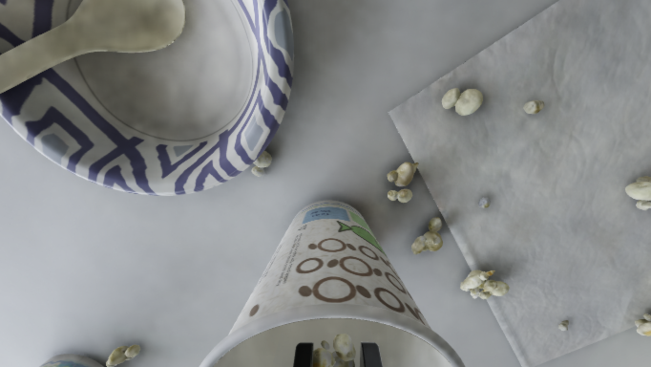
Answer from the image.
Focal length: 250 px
**Question:** which one closer to camera, point (x=282, y=58) or the spoon @ (x=140, y=24)?
**Answer:** point (x=282, y=58)

**Question:** How far does the camera sit from point (x=453, y=362) in millimeters? Number only.
**Answer:** 68

**Question:** how far between the popcorn @ (x=420, y=243) and the spoon @ (x=140, y=24)
Measure in millimeters. Number only.
**Answer:** 212

**Question:** Estimate depth: the popcorn @ (x=420, y=243). Measure in millimeters. Number only.
**Answer:** 170

**Question:** Pick the nearer of point (x=159, y=121) and point (x=257, y=10).
**Answer:** point (x=257, y=10)

**Question:** Where along the depth axis is point (x=408, y=3), counting from the camera in millimeters? Number only.
**Answer:** 139

